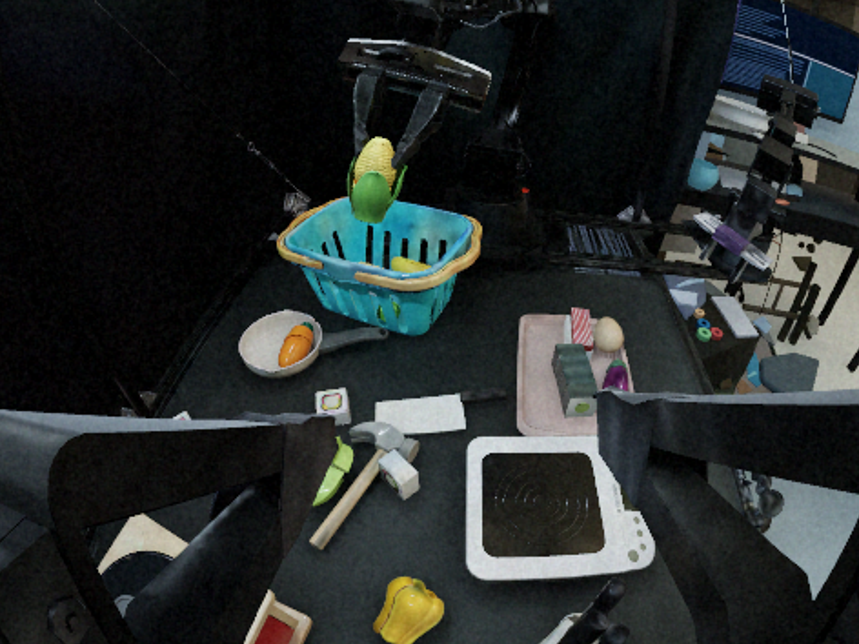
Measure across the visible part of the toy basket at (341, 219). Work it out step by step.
Physical size ≈ 26.0 cm
Edge pixels: (278, 238), (454, 279)
Size in the image = sqrt((454 - 278)^2 + (279 - 238)^2) = 181 px
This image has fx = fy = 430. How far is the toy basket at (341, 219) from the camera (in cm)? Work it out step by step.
Distance = focal length * physical size / size in the image = 430 * 26.0 / 181 = 61.8 cm
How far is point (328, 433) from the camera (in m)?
0.095
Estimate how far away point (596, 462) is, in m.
0.410
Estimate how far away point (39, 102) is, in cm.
24.7
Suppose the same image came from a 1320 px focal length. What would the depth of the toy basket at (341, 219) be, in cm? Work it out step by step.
Distance = focal length * physical size / size in the image = 1320 * 26.0 / 181 = 189.6 cm
